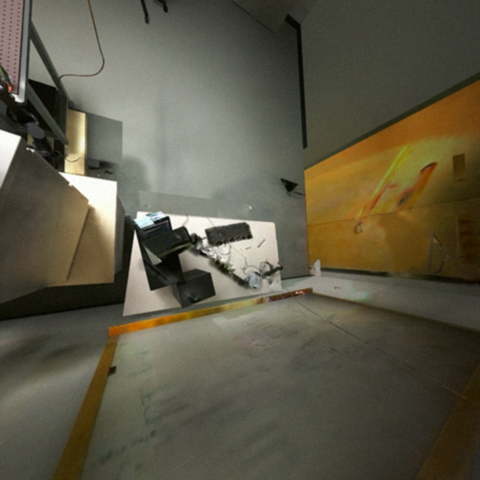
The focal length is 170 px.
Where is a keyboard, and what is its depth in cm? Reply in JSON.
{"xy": [239, 230], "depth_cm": 170.2}
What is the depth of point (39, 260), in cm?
67.2
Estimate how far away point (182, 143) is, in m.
2.233
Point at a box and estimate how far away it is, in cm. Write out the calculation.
Position in the image: (163, 245)
Edge pixels: (163, 233), (173, 256)
Span in the image = sqrt((173 - 163)^2 + (256 - 233)^2) = 25 px
Physical span: about 12.7 cm
Distance = focal length * physical span / span in the image = 170 * 12.7 / 25 = 86.4 cm
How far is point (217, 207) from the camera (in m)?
2.411
